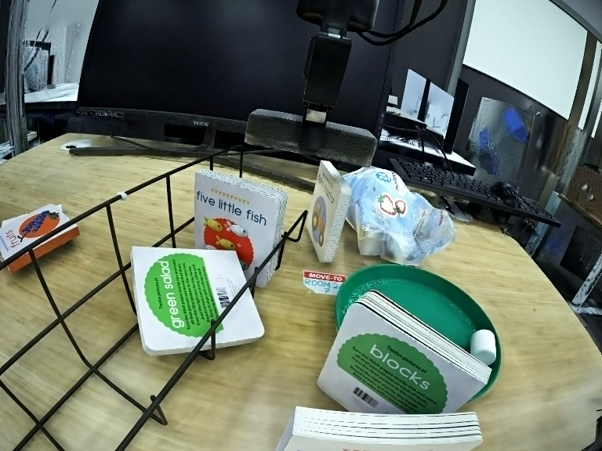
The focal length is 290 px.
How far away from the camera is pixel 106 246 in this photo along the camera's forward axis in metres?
0.292

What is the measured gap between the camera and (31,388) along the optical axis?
0.129 m

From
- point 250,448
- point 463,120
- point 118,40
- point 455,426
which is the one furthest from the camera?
point 463,120

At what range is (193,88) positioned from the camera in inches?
20.68

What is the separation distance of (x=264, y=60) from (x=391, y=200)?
375mm

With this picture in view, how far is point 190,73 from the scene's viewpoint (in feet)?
1.693

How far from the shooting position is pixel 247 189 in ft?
0.807

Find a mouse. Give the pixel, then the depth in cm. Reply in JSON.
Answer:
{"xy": [502, 186], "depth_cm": 53.3}

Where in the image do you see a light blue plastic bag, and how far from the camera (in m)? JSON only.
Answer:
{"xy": [428, 232], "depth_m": 0.372}

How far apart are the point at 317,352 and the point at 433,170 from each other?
1.685 feet

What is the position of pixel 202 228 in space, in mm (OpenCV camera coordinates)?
(-99, 3, 282)

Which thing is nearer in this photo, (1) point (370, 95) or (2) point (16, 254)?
(2) point (16, 254)

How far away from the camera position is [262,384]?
199mm

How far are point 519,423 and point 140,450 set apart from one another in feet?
1.033

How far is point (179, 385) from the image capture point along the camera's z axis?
18.1 cm

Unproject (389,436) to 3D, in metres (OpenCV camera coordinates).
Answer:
(0.035, 0.083, 0.089)

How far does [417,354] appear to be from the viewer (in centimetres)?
13.5

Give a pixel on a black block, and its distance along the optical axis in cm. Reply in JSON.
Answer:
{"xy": [274, 126], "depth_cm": 25.7}

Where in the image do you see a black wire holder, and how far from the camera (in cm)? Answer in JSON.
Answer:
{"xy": [211, 332], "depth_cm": 17.2}

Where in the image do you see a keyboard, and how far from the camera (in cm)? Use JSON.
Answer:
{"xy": [455, 188], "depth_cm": 52.2}

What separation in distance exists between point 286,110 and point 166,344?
1.570 ft

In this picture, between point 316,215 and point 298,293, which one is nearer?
point 298,293
